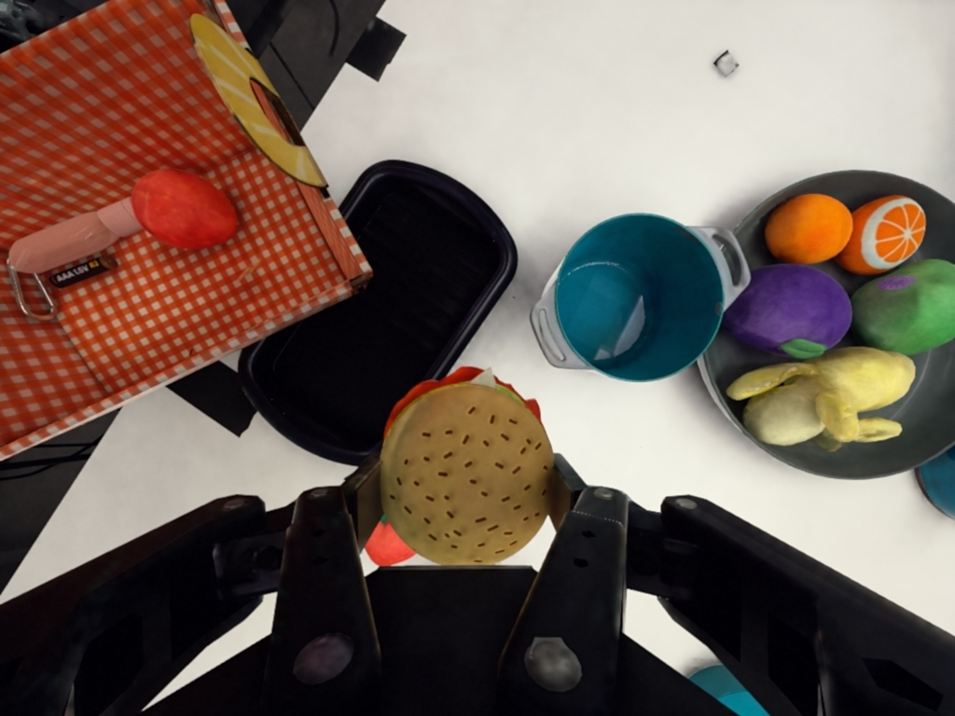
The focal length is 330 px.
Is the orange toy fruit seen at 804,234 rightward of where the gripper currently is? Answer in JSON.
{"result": true}
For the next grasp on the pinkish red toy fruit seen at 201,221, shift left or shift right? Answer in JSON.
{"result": "left"}
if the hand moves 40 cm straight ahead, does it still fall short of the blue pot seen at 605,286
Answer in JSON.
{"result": false}
